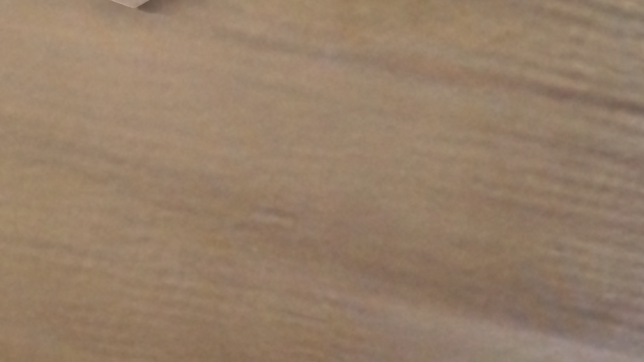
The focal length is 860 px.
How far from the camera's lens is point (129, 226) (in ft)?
0.74

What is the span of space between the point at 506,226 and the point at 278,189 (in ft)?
0.20

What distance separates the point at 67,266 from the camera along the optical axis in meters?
0.23

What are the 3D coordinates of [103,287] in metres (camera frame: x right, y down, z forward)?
(-0.058, 0.028, 0.227)

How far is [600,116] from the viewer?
0.22 m

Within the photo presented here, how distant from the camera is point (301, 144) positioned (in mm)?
222

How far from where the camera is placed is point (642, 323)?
228 mm

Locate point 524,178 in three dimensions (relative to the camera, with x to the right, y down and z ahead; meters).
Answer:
(0.052, -0.001, 0.223)

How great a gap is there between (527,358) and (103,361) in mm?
113

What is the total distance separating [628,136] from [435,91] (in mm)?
51

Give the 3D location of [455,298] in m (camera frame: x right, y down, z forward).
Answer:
(0.035, 0.031, 0.227)

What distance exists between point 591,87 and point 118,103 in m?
0.12

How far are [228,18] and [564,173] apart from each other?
0.312 ft

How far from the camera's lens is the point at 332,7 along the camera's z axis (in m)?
0.22

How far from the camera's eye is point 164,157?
22.3 cm

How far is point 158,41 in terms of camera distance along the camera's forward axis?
0.719 feet

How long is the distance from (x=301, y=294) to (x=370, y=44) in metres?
0.07

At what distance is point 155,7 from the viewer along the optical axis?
0.22m
